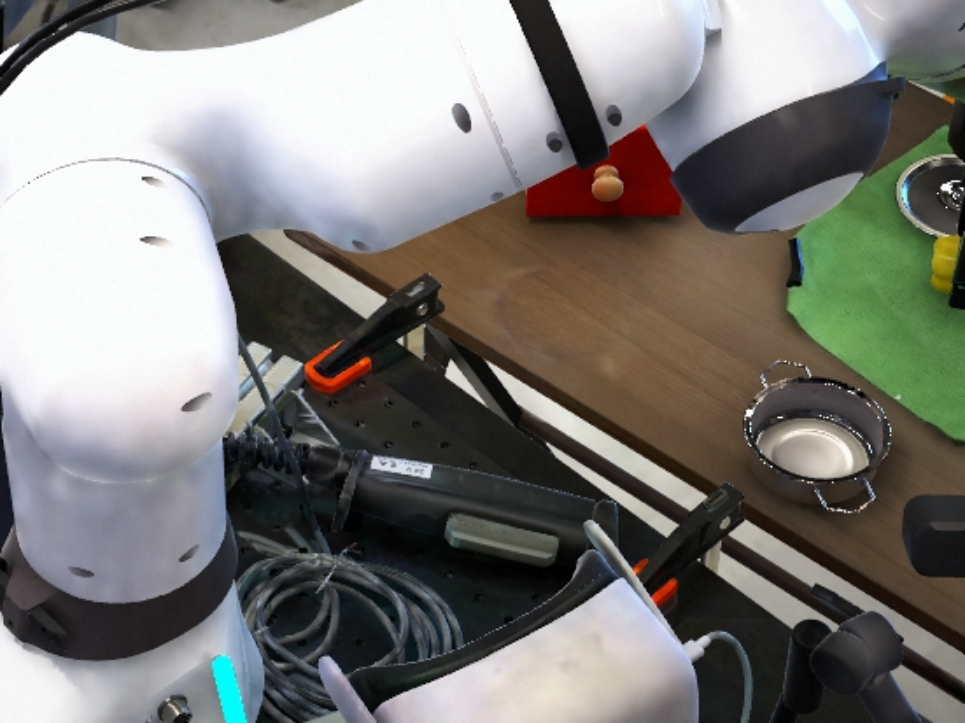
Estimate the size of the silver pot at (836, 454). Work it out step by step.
Real span ≈ 9.9 cm
Edges: (744, 416), (885, 458)
Apparent span = √((885 - 744)² + (458 - 416)²) = 147 px
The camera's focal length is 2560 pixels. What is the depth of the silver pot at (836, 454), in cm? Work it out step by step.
Distance from the camera = focal length · real span / apparent span = 2560 · 9.9 / 147 = 172.4 cm
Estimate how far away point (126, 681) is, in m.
1.332
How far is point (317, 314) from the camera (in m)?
1.734
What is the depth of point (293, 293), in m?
1.748
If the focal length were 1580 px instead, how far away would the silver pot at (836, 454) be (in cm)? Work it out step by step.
Distance from the camera = focal length · real span / apparent span = 1580 · 9.9 / 147 = 106.4 cm
